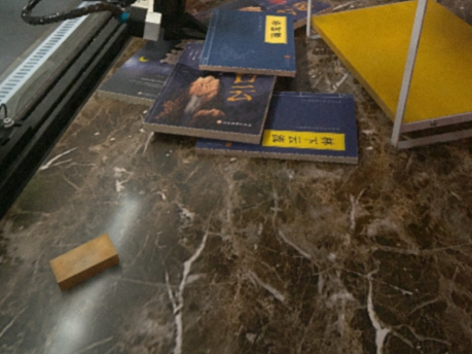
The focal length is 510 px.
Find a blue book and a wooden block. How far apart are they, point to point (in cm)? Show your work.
Blue book: pixel (261, 51), depth ≈ 71.6 cm
Wooden block: pixel (77, 259), depth ≈ 47.5 cm
Difference across the image ≈ 31.1 cm
Depth difference = 71.6 - 47.5 = 24.1 cm
Straight-line distance = √(difference across the image² + depth difference²) = √(31.1² + 24.1²) = 39.3 cm
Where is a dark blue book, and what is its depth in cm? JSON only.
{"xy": [288, 114], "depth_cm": 63.3}
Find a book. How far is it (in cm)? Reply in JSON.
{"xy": [190, 111], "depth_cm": 63.2}
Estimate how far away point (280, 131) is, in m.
0.608
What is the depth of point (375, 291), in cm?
43.1
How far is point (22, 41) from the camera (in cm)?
89.6
